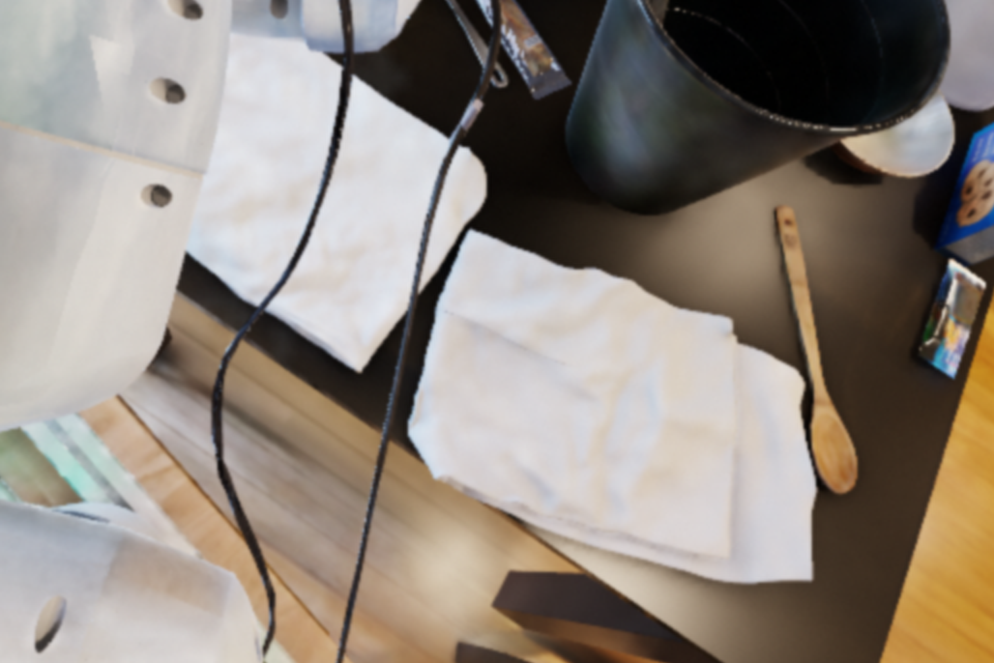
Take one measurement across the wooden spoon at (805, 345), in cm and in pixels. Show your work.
True span ~ 28.6 cm
Edge pixels: (774, 219), (842, 493)
Span in the image = sqrt((842 - 774)**2 + (493 - 219)**2) = 282 px
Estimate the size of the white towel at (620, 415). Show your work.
True span ~ 37.9 cm
Edge pixels: (426, 355), (813, 475)
Span in the image = sqrt((813 - 426)**2 + (475 - 355)**2) = 405 px
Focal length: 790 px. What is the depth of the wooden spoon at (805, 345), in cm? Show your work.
Depth = focal length * true span / span in the image = 790 * 28.6 / 282 = 80.1 cm
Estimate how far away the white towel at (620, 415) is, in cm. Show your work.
Depth = focal length * true span / span in the image = 790 * 37.9 / 405 = 73.9 cm
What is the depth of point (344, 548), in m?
1.39
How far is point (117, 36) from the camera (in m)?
0.24
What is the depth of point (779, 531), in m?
0.72
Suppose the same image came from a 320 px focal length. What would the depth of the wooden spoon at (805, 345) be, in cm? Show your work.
Depth = focal length * true span / span in the image = 320 * 28.6 / 282 = 32.5 cm
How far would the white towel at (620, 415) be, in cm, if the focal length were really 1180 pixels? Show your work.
Depth = focal length * true span / span in the image = 1180 * 37.9 / 405 = 110.4 cm
